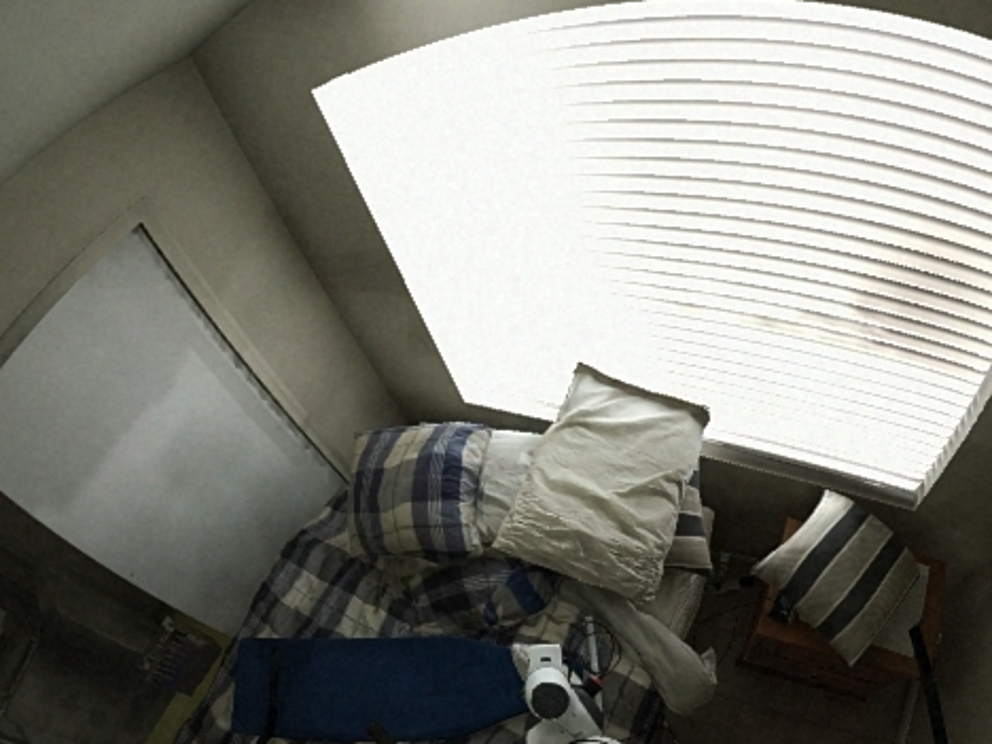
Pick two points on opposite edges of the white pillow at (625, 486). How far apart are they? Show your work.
Physical span ≈ 44.6 cm
Opposite edges: (534, 454), (679, 506)
Span in the image = √((679 - 534)² + (506 - 454)²) = 154 px
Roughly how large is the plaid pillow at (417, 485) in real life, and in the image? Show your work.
Physical span ≈ 42.5 cm
Opposite edges: (412, 556), (422, 426)
Span in the image = √((422 - 412)² + (556 - 426)²) = 130 px
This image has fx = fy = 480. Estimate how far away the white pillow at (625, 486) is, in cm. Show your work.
Depth = focal length × physical span / span in the image = 480 × 44.6 / 154 = 139.0 cm
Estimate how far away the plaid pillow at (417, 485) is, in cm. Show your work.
Depth = focal length × physical span / span in the image = 480 × 42.5 / 130 = 156.9 cm
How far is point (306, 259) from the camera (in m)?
1.722
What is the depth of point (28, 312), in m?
0.908
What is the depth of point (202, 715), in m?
1.471
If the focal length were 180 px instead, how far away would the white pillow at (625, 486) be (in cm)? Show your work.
Depth = focal length × physical span / span in the image = 180 × 44.6 / 154 = 52.1 cm
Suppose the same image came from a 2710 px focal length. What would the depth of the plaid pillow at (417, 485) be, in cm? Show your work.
Depth = focal length × physical span / span in the image = 2710 × 42.5 / 130 = 886.0 cm
